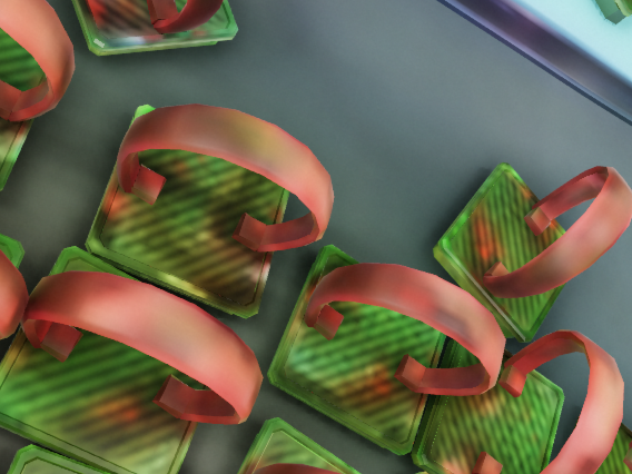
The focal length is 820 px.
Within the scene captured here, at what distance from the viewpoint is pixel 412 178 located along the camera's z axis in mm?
252

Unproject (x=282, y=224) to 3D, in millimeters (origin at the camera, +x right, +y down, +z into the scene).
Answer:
(-8, -3, 205)

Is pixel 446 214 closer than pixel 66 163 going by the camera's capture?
No

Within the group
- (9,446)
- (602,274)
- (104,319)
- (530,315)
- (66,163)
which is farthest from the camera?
(602,274)

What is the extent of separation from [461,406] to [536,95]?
12.5cm

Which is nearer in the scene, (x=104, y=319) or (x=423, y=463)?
(x=104, y=319)

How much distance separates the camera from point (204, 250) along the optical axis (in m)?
0.20

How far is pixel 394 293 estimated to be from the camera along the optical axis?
0.596 ft

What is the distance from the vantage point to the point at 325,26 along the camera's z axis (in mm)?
253

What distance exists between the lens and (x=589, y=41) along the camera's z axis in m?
0.32

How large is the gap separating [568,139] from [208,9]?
15.3 cm

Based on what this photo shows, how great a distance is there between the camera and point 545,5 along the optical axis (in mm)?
308

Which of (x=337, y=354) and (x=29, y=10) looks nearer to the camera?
(x=29, y=10)

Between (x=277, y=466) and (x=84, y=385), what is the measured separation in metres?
0.04

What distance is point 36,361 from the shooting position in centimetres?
17.2

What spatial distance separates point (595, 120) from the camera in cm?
30.8

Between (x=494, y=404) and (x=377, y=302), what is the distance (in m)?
0.07

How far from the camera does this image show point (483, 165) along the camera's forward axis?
27.0cm

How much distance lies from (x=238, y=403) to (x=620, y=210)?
0.12m

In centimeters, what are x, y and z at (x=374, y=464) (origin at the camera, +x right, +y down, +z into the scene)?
(1.5, 6.0, 21.5)

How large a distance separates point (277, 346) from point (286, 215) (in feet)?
0.12

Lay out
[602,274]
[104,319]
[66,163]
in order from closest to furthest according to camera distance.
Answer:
[104,319], [66,163], [602,274]

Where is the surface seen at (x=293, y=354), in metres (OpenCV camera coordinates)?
(-0.006, 0.029, 0.204)
